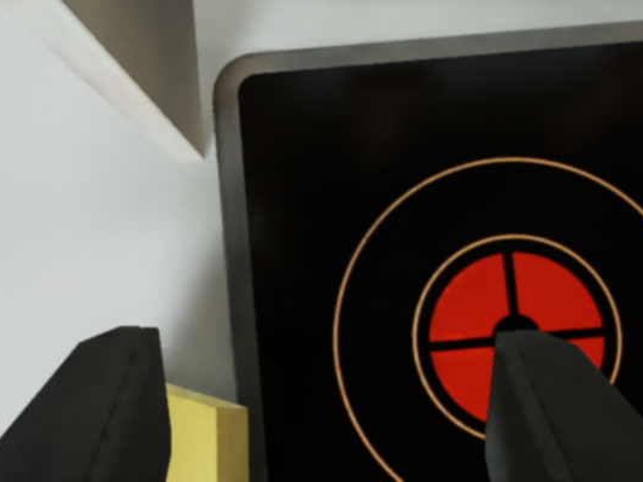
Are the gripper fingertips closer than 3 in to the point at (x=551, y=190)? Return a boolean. false
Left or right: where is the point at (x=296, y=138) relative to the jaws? I'd say left.
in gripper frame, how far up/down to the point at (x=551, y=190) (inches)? It's 0.8 in down.
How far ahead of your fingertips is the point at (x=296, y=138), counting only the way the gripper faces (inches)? I'd say 4.9 in.
